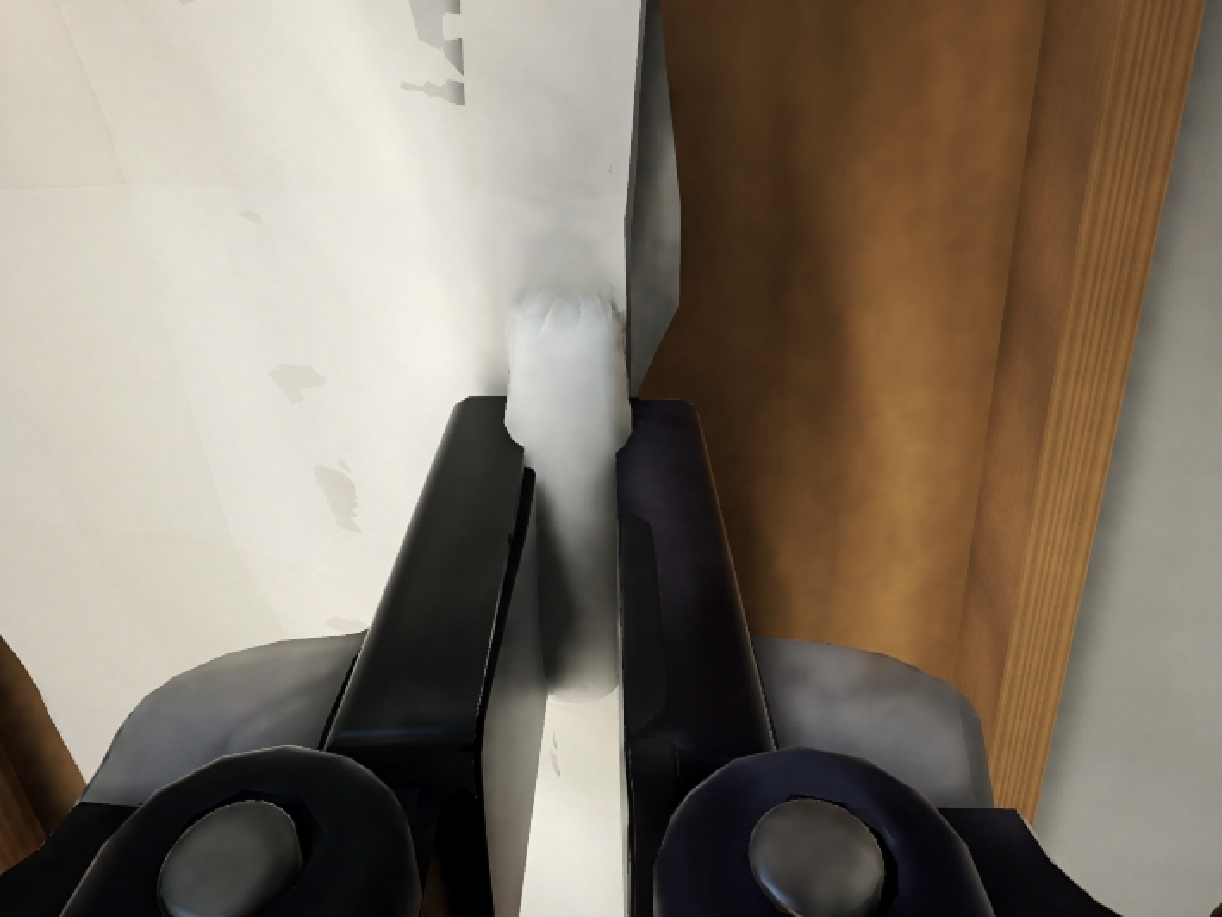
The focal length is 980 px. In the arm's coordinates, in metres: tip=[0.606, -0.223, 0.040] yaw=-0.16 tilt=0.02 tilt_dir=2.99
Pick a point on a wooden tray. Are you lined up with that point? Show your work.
Wooden tray: at (1112, 204)
Going straight down, the gripper lands at: (593, 296)
Error right in the image ≈ 0.053 m
Error up in the image ≈ 0.016 m
Image right, in the arm's axes = (cos(yaw), sin(yaw)) = (cos(-0.16), sin(-0.16)) = (0.987, -0.159)
Image up, in the arm's axes = (-sin(yaw), cos(yaw)) = (0.159, 0.987)
Move = error right × image right + error up × image up = 0.053 × (0.987, -0.159) + 0.016 × (0.159, 0.987) = (0.055, 0.007) m
New position = tip + move = (0.606, -0.223) + (0.055, 0.007) = (0.661, -0.216) m
Distance to move = √(0.055² + 0.007²) = 0.055 m
Lined up (within 0.02 m)? 0.055 ≥ 0.02, so no
